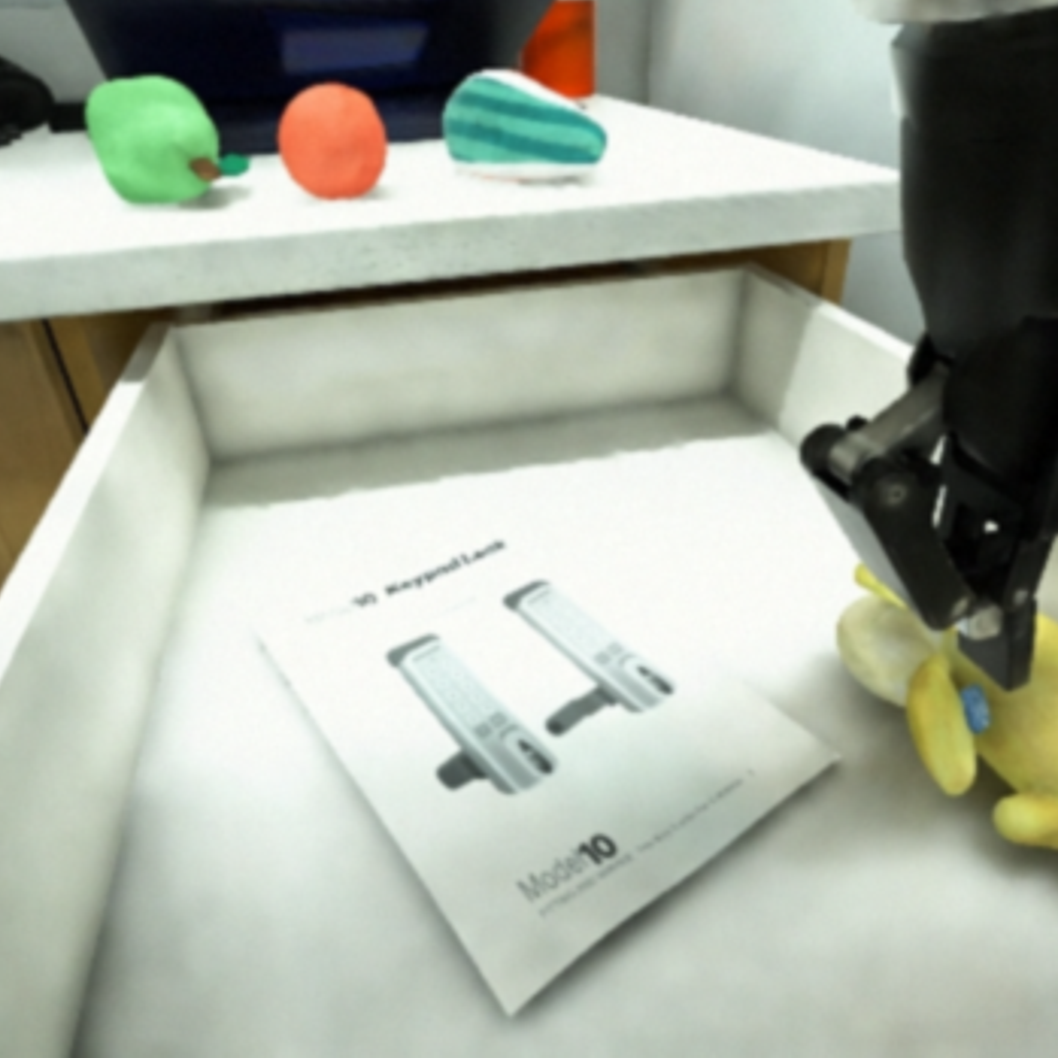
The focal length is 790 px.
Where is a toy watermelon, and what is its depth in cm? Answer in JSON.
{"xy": [501, 131], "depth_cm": 42.1}
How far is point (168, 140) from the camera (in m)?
0.390
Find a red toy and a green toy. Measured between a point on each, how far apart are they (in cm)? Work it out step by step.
Red toy: at (319, 150), depth ≈ 39.0 cm
Green toy: at (153, 125), depth ≈ 39.1 cm
Offset in the image plane ≈ 8.4 cm
Depth offset = 39.1 − 39.0 = 0.1 cm
Distance = √(offset in the image plane² + depth offset²) = √(8.4² + 0.1²) = 8.4 cm
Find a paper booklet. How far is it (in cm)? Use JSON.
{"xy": [513, 701], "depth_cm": 32.3}
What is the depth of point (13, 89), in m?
0.703
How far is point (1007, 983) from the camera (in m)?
0.227
